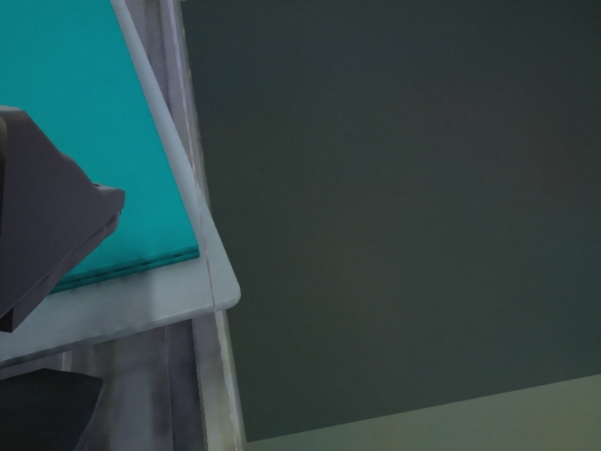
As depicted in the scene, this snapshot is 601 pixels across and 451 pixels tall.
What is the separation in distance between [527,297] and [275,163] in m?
0.62

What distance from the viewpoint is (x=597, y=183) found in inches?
57.63

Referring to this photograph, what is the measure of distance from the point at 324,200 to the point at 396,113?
0.38 m

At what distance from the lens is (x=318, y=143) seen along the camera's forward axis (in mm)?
1624

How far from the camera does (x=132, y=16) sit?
0.41 meters

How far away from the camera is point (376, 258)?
131.2cm

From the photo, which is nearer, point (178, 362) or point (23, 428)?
point (23, 428)

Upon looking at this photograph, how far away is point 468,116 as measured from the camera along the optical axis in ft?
5.55

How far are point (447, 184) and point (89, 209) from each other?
1.41 metres

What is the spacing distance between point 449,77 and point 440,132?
0.27 meters

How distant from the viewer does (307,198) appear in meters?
1.46

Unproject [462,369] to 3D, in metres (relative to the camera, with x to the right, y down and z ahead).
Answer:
(0.249, 0.220, 1.106)

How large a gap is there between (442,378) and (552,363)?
0.17 metres

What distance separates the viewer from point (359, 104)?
5.756 ft

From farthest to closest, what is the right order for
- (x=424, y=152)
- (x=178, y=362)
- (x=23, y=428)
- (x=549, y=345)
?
1. (x=424, y=152)
2. (x=549, y=345)
3. (x=178, y=362)
4. (x=23, y=428)

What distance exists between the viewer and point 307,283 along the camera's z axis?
126.8 centimetres

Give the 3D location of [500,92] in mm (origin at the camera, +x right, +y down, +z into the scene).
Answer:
(492, -328, 1775)

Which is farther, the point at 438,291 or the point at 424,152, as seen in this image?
the point at 424,152

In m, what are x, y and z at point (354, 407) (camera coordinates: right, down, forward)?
(0.080, 0.267, 1.059)

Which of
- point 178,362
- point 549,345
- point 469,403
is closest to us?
point 178,362

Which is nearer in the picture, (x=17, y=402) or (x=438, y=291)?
(x=17, y=402)

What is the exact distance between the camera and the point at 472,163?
1.54 meters

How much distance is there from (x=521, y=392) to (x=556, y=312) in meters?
0.19
